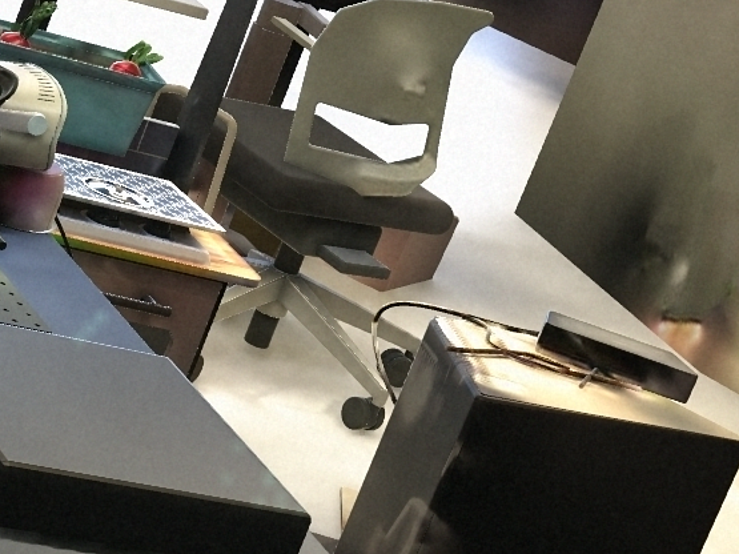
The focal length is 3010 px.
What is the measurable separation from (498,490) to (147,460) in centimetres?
170.7

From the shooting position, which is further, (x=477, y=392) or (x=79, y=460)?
(x=477, y=392)

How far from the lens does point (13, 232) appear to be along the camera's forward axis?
322.3 centimetres

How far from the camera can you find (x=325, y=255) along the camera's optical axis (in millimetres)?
5385

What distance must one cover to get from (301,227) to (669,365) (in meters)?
1.113

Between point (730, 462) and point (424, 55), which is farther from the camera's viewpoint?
point (424, 55)

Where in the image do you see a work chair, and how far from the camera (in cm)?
[402, 40], 530.4 cm

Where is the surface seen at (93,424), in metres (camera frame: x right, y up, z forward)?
(-0.236, -0.126, 2.574)

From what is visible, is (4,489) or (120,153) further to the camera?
(120,153)

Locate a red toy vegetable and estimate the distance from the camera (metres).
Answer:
[40,12], 3.888 metres

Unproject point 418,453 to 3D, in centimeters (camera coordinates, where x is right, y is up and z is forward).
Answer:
(7.0, -25.1, 427.7)

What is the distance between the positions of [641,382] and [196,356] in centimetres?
81.3

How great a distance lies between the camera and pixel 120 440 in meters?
2.562

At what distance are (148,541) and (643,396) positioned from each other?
202.3cm

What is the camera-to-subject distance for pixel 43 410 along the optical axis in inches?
100.69

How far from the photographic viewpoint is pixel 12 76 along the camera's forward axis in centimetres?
323.4

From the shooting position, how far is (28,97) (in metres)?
3.185

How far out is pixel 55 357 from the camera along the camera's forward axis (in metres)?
2.701

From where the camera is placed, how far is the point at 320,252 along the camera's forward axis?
539.6 cm
